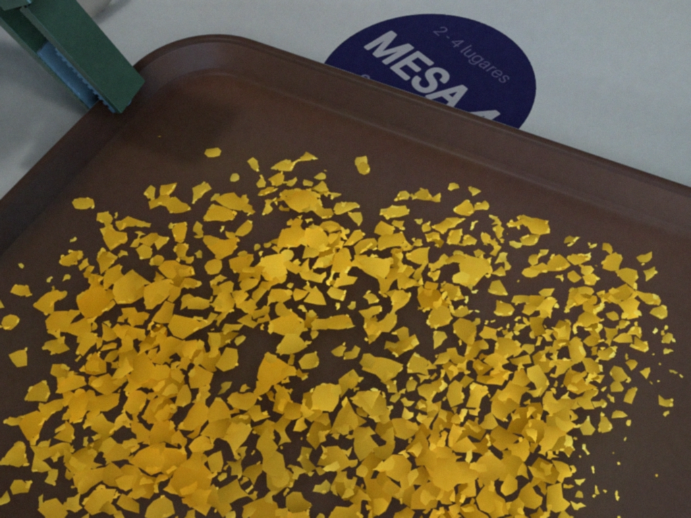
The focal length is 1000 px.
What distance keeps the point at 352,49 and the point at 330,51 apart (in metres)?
0.01

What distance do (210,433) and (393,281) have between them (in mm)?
111

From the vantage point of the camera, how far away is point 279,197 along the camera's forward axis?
50.0cm

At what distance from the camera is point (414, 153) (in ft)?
1.69

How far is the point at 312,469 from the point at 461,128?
196 mm

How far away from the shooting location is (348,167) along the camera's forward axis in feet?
1.68

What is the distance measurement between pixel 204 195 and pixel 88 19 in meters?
0.11

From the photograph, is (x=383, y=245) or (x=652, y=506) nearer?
(x=652, y=506)

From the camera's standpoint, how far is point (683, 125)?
1.696 feet

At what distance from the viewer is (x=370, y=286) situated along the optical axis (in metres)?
0.47

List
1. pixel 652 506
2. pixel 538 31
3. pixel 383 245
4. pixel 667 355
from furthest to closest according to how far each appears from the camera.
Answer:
1. pixel 538 31
2. pixel 383 245
3. pixel 667 355
4. pixel 652 506

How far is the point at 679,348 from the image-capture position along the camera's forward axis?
0.43 metres

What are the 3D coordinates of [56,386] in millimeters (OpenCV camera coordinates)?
(-130, 57, 447)

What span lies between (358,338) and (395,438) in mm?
53

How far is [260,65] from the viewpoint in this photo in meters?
0.55

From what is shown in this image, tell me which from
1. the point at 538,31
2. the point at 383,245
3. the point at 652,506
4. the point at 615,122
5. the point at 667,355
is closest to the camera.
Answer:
the point at 652,506

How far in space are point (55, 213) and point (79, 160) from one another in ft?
0.11

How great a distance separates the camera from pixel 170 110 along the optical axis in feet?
1.80

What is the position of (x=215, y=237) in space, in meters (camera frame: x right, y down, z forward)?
(-0.064, -0.010, 0.488)

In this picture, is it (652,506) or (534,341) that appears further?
(534,341)

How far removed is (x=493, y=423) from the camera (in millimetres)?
412

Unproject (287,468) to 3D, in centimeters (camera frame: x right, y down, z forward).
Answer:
(-2.4, 8.7, 41.3)

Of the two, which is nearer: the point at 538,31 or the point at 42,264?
the point at 42,264
